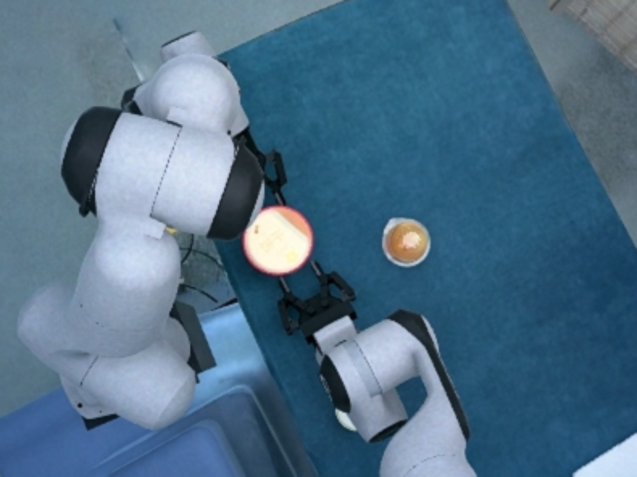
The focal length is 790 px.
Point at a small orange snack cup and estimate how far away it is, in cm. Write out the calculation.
Location: (407, 245)
Endpoints: (382, 242), (430, 242)
Size in pixels = 430 - 382 = 48 px
True size ≈ 9.1 cm
Distance = focal length × true size / size in pixels = 790 × 9.1 / 48 = 149.8 cm
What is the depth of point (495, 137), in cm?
152.7
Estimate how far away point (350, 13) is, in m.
1.535
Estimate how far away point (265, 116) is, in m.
1.487
